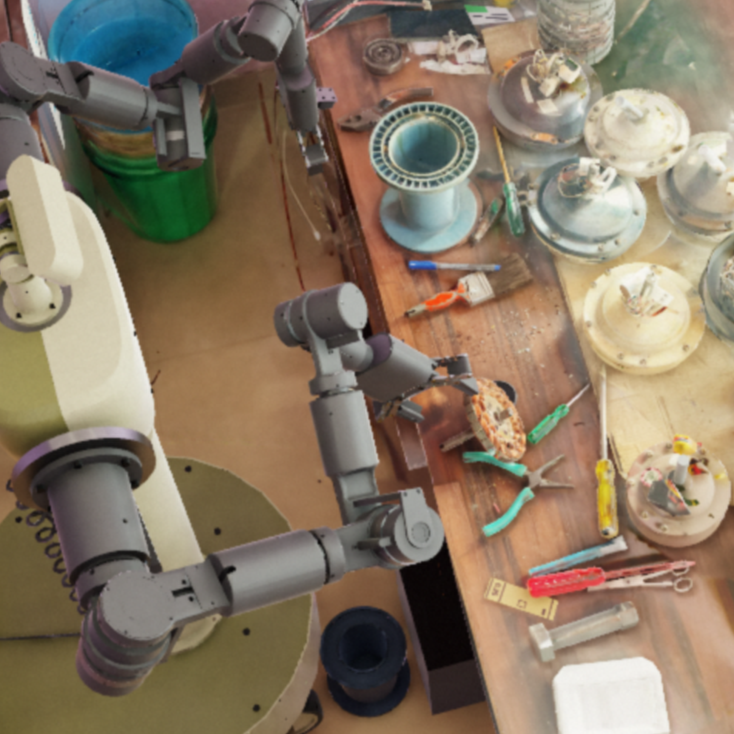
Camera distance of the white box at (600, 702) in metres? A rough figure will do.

2.3 meters.

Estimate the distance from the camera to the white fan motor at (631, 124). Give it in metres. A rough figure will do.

2.6 meters.

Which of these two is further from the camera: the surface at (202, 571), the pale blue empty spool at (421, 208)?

The pale blue empty spool at (421, 208).

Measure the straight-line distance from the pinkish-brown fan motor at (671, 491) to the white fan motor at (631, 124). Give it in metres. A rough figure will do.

0.6 meters.

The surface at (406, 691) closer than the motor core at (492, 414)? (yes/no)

No.

